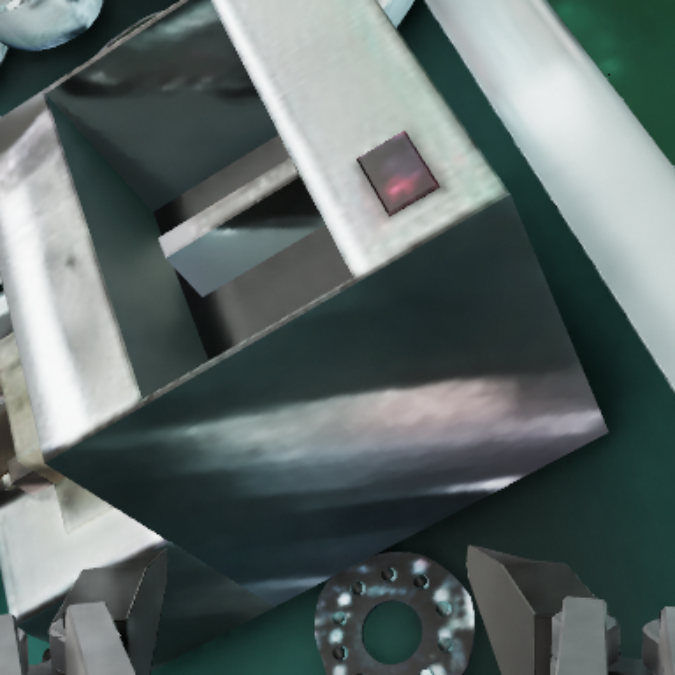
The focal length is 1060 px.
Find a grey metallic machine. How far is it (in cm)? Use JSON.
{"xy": [241, 217], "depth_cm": 31.0}
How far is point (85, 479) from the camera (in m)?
0.277
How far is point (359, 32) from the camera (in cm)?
28.7
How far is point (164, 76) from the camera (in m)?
0.347
